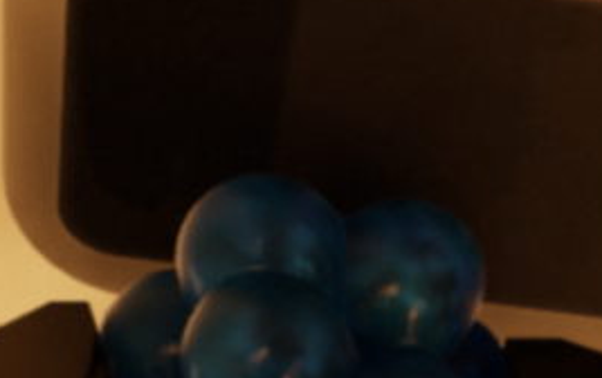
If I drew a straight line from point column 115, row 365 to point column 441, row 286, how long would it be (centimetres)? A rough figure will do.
3

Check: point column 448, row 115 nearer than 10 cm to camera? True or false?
False.

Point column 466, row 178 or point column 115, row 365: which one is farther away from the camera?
point column 466, row 178

